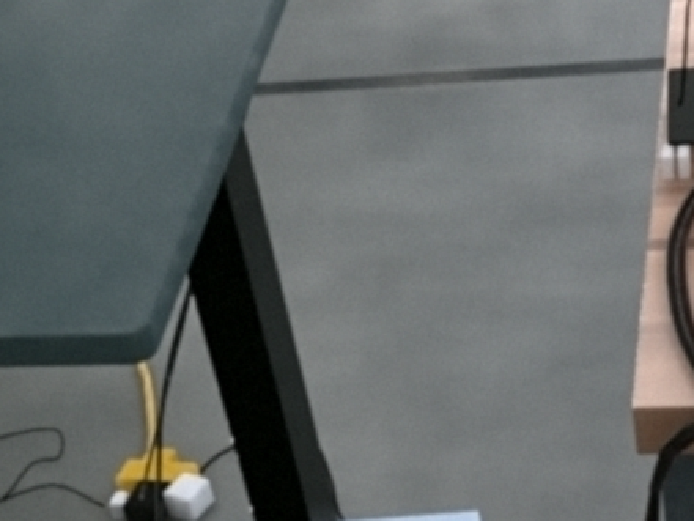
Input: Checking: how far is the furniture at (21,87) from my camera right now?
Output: Approx. 1.37 meters
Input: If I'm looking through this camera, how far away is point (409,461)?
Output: Approx. 2.27 meters
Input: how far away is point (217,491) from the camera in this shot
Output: Approx. 2.29 meters
